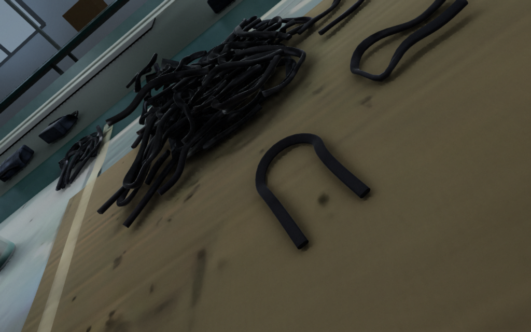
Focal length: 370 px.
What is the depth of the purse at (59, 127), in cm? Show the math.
True size ≈ 5.3 cm
Endpoints: (41, 138), (77, 117)
Size in pixels = √((77 - 41)² + (138 - 117)²) = 42 px
Distance = focal length × true size / size in pixels = 370 × 5.3 / 42 = 46.7 cm
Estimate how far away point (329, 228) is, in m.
0.106
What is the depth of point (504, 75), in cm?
10.5
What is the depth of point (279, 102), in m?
0.176
